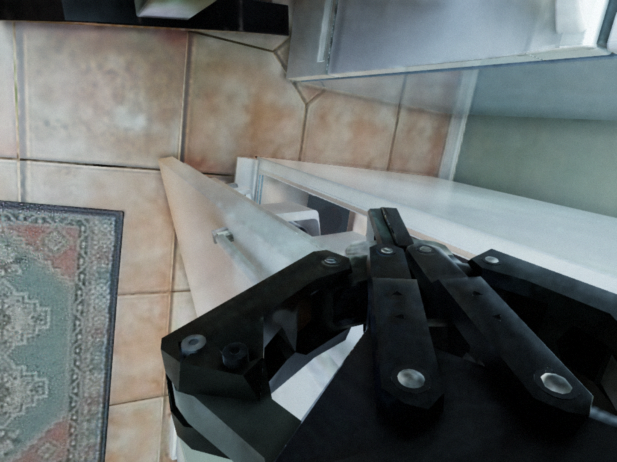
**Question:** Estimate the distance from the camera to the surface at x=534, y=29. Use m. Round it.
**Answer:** Maybe 0.48 m.

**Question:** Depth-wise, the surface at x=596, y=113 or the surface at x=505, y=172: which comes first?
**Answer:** The surface at x=596, y=113 is closer to the camera.

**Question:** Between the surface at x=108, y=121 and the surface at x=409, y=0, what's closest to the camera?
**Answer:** The surface at x=409, y=0, by the look of it.

